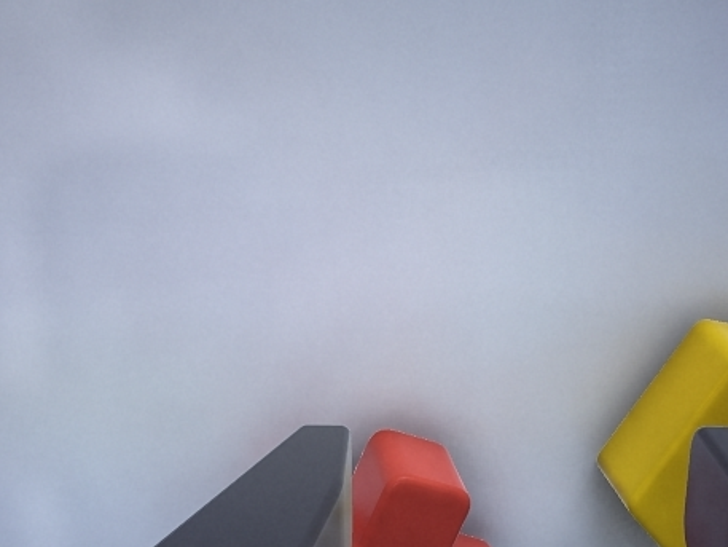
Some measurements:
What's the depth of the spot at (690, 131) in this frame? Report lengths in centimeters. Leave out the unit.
15.0
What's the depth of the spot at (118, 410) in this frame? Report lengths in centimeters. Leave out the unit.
15.0
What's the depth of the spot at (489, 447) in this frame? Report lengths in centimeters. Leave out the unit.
16.1
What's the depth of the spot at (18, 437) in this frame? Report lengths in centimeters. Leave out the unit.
14.9
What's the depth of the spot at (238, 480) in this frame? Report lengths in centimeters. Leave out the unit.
9.2
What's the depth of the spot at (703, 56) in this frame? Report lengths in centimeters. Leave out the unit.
14.7
